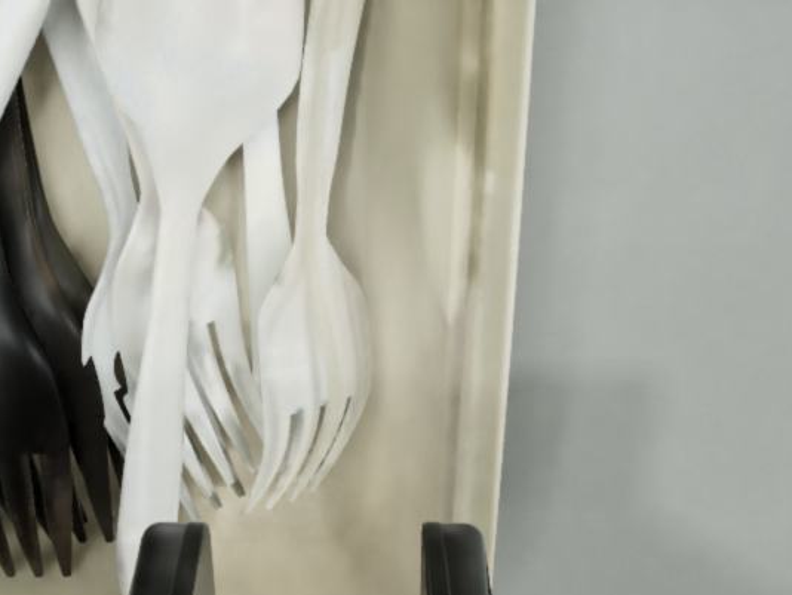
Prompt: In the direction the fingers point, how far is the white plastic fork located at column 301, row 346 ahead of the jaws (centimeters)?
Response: 10.7 cm.

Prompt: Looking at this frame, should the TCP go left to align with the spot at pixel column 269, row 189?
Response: Yes.

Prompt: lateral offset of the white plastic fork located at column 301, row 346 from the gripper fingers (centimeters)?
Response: Left by 0.7 cm.

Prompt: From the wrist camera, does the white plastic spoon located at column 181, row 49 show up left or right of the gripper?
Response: Left.

